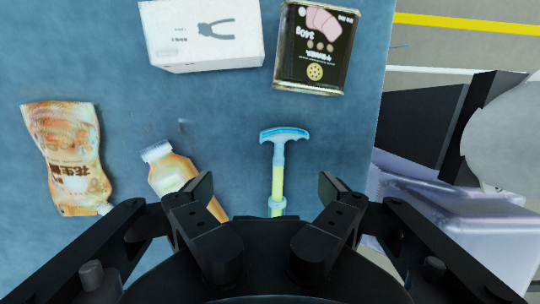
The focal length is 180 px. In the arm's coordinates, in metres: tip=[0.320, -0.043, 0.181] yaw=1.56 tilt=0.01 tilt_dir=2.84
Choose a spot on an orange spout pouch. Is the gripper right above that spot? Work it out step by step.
Orange spout pouch: pixel (72, 149)
Going straight down, the gripper lands at: (265, 143)
Offset right in the picture ≈ -0.279 m
Offset up in the picture ≈ -0.004 m
Picture right, in the arm's axes = (cos(yaw), sin(yaw)) = (cos(1.56), sin(1.56)) = (0.011, 1.000)
Picture up, in the arm's axes = (-sin(yaw), cos(yaw)) = (-1.000, 0.011)
Move = offset right × picture right + offset up × picture up = -0.279 × (0.011, 1.000) + (-0.004) × (-1.000, 0.011) = (0.001, -0.279) m
Target = tip + move = (0.320, -0.043) + (0.001, -0.279) = (0.321, -0.322) m
Distance to move = √(0.001² + (-0.279)²) = 0.279 m
Lined up (within 0.02 m)? 0.279 ≥ 0.02, so no
